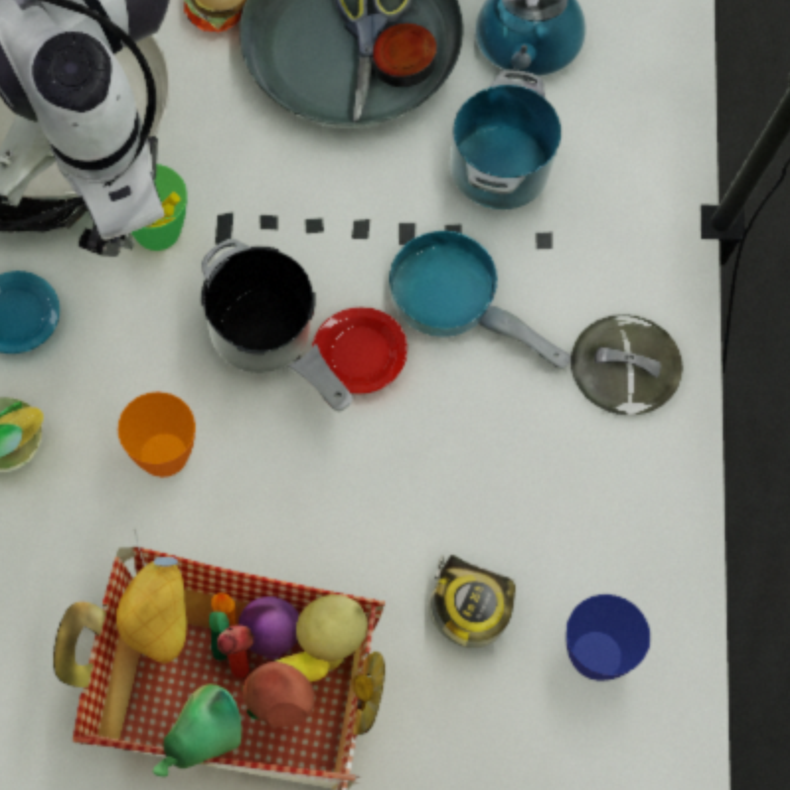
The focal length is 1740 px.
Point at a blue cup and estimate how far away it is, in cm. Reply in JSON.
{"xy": [591, 634], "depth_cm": 170.0}
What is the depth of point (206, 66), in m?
1.990
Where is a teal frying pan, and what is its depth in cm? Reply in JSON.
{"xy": [429, 299], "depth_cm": 185.3}
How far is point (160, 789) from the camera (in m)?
1.671
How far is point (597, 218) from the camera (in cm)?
188.1
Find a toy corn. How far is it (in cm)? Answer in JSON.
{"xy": [4, 439], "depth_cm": 177.0}
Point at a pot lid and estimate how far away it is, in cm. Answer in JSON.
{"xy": [636, 362], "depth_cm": 179.0}
